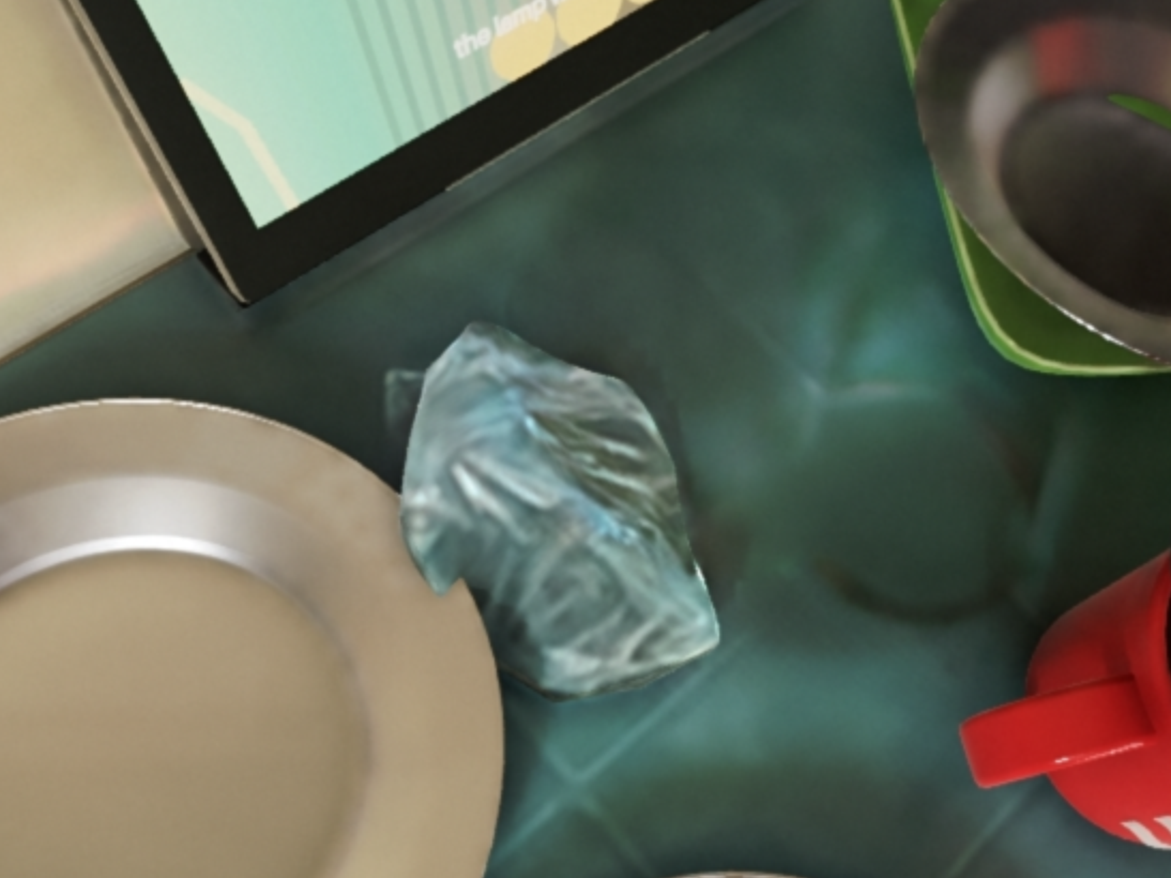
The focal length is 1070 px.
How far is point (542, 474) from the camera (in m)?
0.329
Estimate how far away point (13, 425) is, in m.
0.319
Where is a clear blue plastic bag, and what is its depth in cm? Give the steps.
Pixel: (527, 500)
Endpoints: (456, 338), (632, 689)
Size in pixels = √((632 - 456)² + (689 - 338)²) = 393 px
Real size ≈ 12.0 cm
Depth = focal length × real size / size in pixels = 1070 × 12.0 / 393 = 32.7 cm
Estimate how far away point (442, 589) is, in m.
0.321
